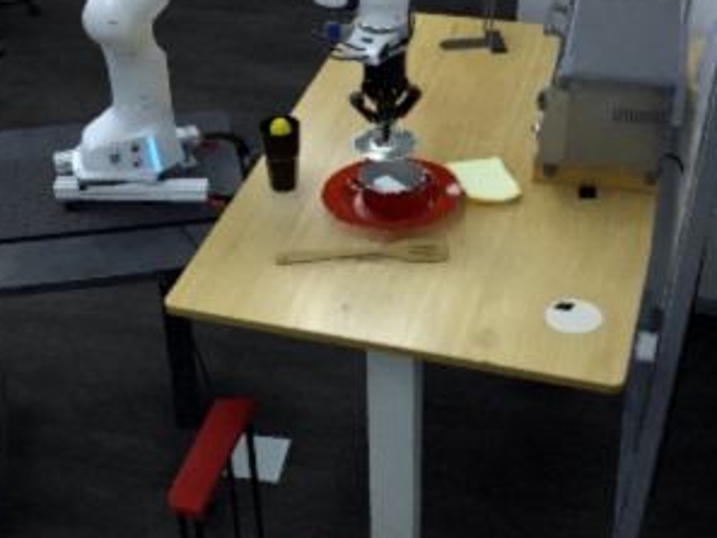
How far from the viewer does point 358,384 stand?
3.228 metres

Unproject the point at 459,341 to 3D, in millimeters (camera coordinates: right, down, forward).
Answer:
(160, 115, 2030)

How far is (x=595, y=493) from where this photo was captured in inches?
114.02

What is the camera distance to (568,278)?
216.1cm

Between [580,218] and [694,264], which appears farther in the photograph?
[580,218]

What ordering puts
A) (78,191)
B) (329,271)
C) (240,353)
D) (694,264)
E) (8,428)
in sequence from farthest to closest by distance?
1. (240,353)
2. (8,428)
3. (78,191)
4. (329,271)
5. (694,264)

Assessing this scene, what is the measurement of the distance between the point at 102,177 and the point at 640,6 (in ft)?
3.516

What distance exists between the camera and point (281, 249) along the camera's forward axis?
2254mm

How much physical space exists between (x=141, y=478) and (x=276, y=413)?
38.1 centimetres

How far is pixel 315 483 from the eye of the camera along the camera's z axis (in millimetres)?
2940

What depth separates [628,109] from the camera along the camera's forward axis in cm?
223.9

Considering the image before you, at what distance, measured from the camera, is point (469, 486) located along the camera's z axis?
2.923 metres

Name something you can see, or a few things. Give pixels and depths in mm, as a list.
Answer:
- bread slice [491,184]: 2380 mm
- grey toaster oven [645,75]: 2212 mm
- wooden utensil [428,252]: 2230 mm
- silver metal pot [401,170]: 2393 mm
- black cup [288,143]: 2339 mm

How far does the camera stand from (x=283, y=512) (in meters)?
2.865

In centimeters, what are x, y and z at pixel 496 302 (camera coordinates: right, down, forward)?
(22.6, 5.6, 211.1)

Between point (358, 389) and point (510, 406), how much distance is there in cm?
38.2

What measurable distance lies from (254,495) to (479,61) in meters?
1.062

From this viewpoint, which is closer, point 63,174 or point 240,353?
point 63,174
